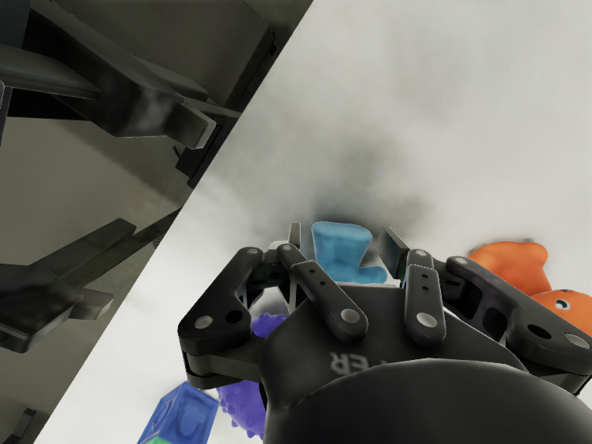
Operator: Relative to the gripper, where exactly is pixel (236,206): left/right, above/below, ahead/behind? Use a full sentence.
Robot: The hand-frame displacement from the fingertips to pixel (236,206) is 8.1 centimeters to the left, 1.6 centimeters up and 1.3 centimeters forward.
Operator: Quick one: in the hand's frame, is pixel (573,249) up or down from the tool line, and how far? Use a full sentence.
Robot: Looking through the wrist camera, the vertical separation between the gripper's forward line and pixel (573,249) is 1.5 centimeters down.
Operator: With 2 centimeters more along my pointing direction, would I still be short of pixel (468,63)? Yes or no?
Robot: No
Operator: How far ahead along the tool axis is pixel (573,249) from the TCP? Use a full sentence.
Robot: Counting only the direction the gripper points, pixel (573,249) is ahead of the jaw tips by 0.5 centimeters.
Operator: How far should you strafe to line up with pixel (573,249)? Use a full sentence.
Robot: To be in line with pixel (573,249), the fingertips should slide 19.1 centimeters to the right.
Operator: Can you see if pixel (468,63) is left of the fingertips? Yes or no?
Robot: No
